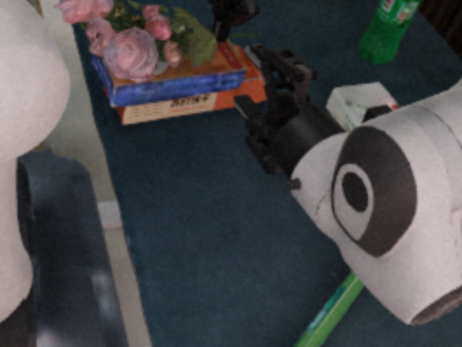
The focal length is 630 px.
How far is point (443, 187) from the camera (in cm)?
45.1
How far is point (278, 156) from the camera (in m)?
0.63
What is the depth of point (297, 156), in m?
0.60
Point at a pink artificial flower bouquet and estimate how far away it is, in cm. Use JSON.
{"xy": [124, 46], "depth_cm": 77.1}
